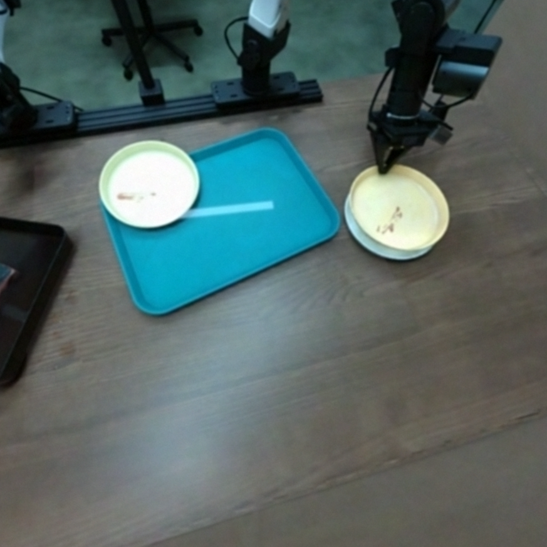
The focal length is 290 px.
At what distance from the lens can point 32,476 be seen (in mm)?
413

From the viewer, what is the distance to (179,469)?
1.402ft

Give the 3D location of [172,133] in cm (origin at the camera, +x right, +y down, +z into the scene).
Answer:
(-23.0, -32.1, 63.5)

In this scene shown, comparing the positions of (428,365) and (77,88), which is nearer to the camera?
(428,365)

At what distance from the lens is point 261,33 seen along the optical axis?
0.498 m

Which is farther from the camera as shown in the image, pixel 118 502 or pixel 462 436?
pixel 462 436

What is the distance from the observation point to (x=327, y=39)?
1920 millimetres

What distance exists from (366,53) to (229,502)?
7.966 feet

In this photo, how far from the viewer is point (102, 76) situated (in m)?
1.683

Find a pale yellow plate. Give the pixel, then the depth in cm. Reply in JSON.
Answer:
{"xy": [148, 177], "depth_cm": 56.4}

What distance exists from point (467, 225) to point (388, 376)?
0.354 metres

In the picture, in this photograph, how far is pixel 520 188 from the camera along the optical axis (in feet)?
2.090

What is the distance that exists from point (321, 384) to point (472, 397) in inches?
9.55

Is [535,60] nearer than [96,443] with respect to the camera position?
No

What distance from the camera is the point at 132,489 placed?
1.365 feet

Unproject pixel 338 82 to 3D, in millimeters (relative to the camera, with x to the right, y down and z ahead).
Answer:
(165, -494, 722)

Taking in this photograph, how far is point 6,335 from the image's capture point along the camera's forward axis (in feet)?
1.512

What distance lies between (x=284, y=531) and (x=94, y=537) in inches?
10.31
